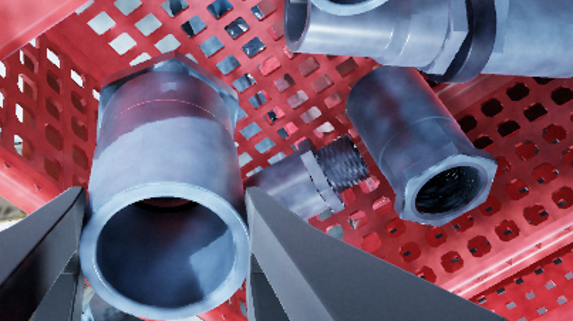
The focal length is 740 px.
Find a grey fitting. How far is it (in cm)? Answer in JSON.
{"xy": [171, 179], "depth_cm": 13.6}
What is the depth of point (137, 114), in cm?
16.1
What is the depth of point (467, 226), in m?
0.31
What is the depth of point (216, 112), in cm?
17.1
